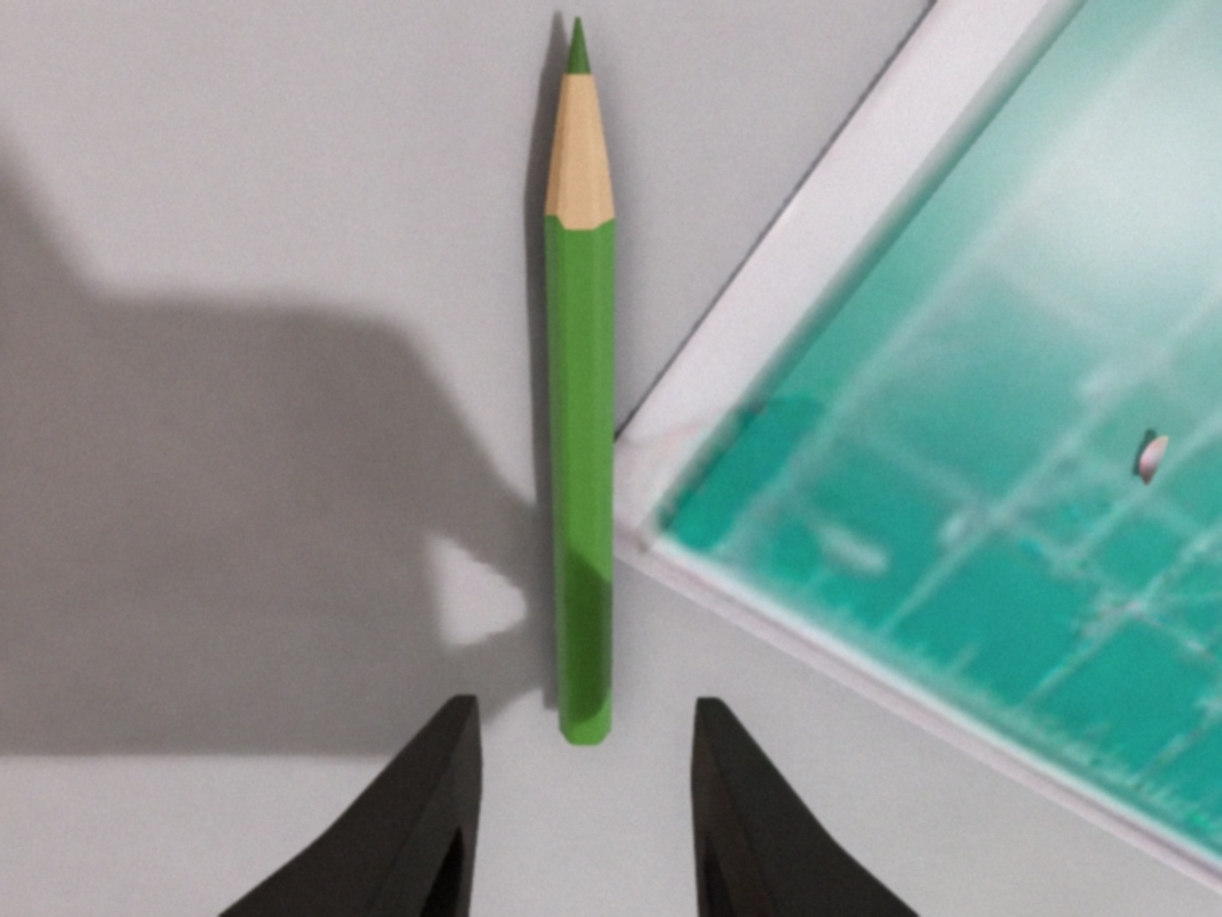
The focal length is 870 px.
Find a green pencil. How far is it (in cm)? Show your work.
Location: (576, 454)
Edge pixels: (579, 17), (579, 744)
Apparent span = 744 − 17 = 727 px
True span ≈ 9.3 cm
Depth = focal length × true span / apparent span = 870 × 9.3 / 727 = 11.1 cm
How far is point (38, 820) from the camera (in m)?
0.144
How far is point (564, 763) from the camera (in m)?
0.139
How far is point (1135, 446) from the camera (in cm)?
11.2
